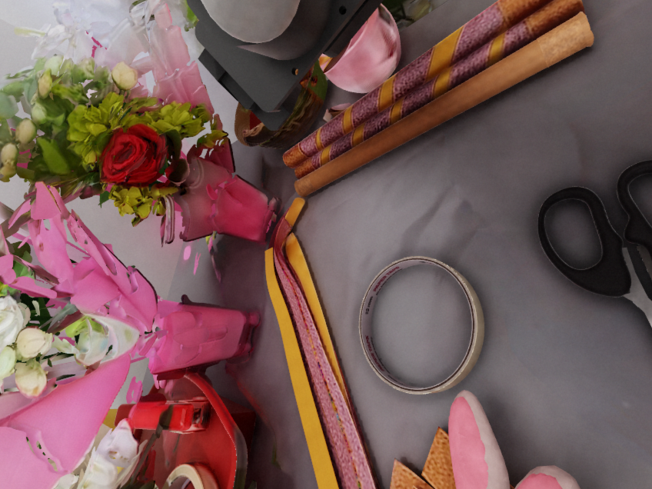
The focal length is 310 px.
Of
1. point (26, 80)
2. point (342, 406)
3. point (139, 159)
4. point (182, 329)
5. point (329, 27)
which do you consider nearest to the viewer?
point (329, 27)

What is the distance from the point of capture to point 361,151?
0.259 meters

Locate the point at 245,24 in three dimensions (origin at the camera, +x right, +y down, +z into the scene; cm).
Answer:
(-3.0, -8.3, 11.6)

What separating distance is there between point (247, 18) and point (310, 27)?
0.050 m

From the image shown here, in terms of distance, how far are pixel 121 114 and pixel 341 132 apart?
0.187 meters

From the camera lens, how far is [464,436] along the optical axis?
123 millimetres

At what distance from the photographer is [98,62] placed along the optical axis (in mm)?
320

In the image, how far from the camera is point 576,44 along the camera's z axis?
0.162m

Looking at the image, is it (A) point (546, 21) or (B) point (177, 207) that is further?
(B) point (177, 207)

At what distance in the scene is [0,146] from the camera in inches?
11.56

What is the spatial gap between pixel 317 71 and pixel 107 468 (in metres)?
0.400

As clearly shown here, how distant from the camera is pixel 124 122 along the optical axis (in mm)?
275

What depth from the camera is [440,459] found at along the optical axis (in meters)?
0.157

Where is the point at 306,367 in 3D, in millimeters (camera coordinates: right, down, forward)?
(-15, 97, 250)

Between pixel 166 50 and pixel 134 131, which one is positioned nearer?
pixel 134 131

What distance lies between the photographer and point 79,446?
0.753 ft

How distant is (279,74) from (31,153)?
0.276m
